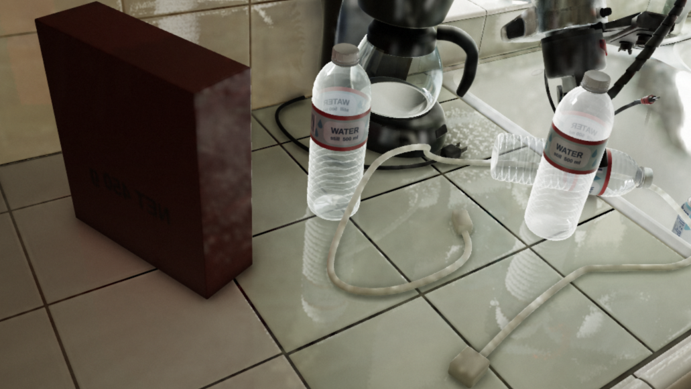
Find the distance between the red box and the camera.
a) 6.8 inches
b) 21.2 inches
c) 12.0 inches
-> b
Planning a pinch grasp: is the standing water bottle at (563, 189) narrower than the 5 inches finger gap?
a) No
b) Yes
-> b
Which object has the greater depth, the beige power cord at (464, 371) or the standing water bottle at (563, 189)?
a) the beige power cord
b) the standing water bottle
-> b
